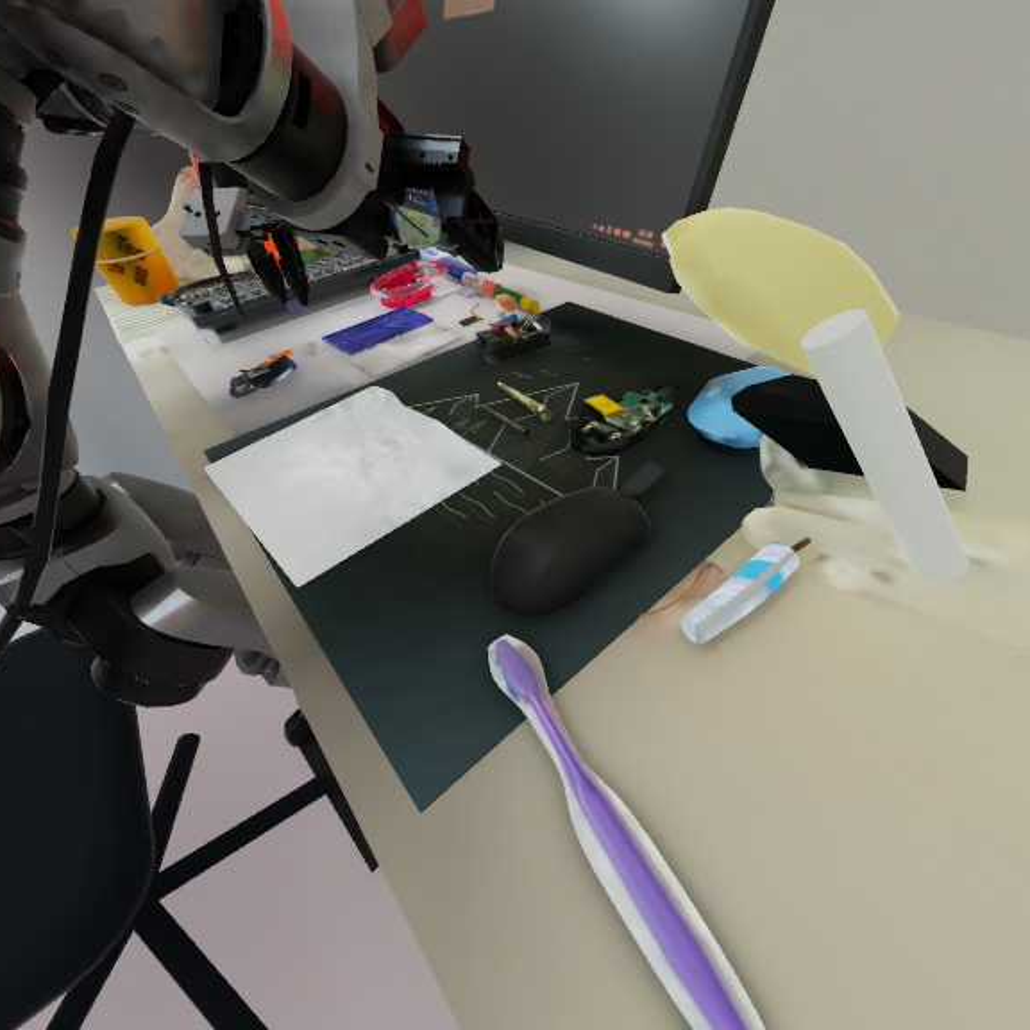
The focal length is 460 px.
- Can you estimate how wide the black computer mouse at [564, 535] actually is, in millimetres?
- about 61 mm
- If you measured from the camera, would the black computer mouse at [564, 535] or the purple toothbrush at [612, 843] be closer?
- the purple toothbrush
